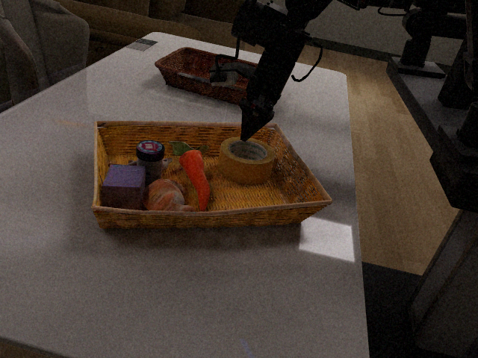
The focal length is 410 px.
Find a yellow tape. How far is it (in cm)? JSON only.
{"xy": [234, 153], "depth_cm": 86.7}
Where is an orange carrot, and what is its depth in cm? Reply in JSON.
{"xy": [186, 159], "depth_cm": 78.6}
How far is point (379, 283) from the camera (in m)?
1.350
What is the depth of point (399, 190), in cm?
242.2
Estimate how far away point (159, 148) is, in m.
0.712
